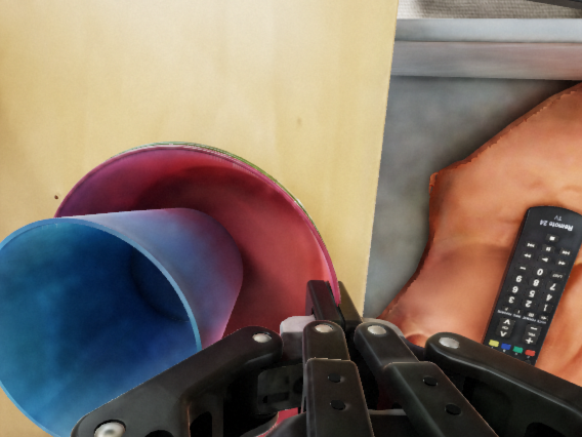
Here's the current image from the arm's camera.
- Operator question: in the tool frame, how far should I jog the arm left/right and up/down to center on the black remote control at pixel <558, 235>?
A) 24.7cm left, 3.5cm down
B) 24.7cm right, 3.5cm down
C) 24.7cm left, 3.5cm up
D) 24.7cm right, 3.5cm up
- B
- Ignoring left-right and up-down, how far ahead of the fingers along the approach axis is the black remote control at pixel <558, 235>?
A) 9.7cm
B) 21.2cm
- B
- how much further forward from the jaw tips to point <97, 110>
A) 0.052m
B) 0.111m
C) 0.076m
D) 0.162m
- B
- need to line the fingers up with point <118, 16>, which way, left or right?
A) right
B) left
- B
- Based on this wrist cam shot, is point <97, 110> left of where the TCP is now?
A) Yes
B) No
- A
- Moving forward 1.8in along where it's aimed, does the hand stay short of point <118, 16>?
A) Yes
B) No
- A
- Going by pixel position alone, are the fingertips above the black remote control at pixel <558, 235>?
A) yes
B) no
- B
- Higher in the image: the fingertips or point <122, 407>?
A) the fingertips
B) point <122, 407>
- A
